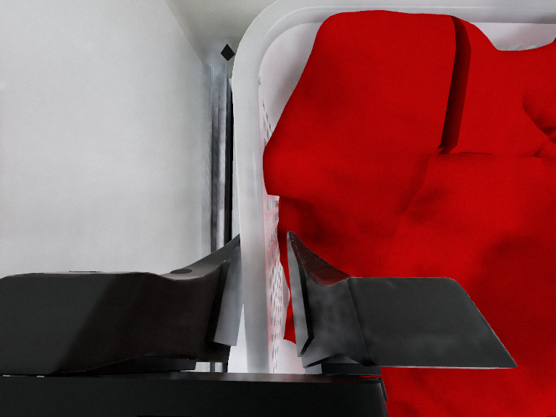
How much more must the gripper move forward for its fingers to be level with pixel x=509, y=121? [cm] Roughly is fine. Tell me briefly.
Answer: Roughly 1 centimeter ahead of the tips.
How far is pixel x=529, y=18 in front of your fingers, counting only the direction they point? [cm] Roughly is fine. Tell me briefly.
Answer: Around 7 centimeters forward.
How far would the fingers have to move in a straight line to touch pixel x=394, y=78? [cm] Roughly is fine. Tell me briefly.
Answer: Looks like 11 centimeters.
